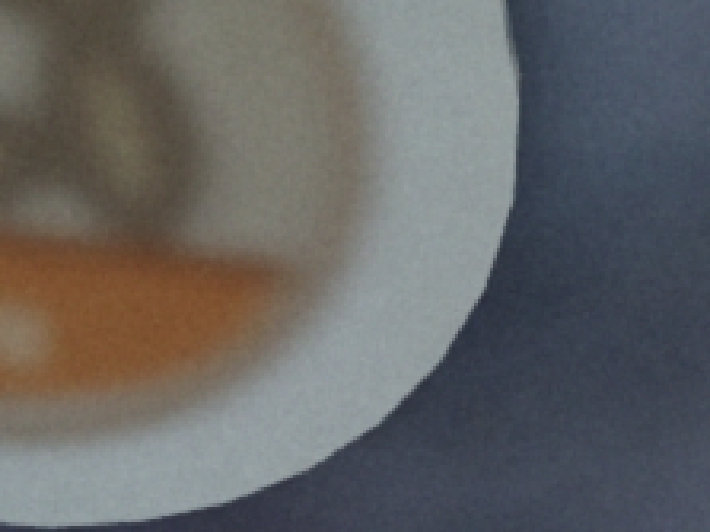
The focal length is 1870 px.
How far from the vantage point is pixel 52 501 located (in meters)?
0.06

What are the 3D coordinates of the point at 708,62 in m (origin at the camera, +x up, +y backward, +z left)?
(0.006, -0.053, -0.010)

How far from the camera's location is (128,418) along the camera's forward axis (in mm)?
61

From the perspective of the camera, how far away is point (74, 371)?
0.197ft

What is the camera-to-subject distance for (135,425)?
0.06 m

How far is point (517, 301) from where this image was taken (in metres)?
0.06

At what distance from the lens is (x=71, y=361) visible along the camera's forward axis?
0.06m

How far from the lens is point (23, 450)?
0.206 ft

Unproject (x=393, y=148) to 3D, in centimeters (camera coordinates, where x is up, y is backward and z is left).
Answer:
(0.3, -5.3, -0.1)

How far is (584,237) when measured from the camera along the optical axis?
0.06 m

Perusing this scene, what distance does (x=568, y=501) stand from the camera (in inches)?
2.54
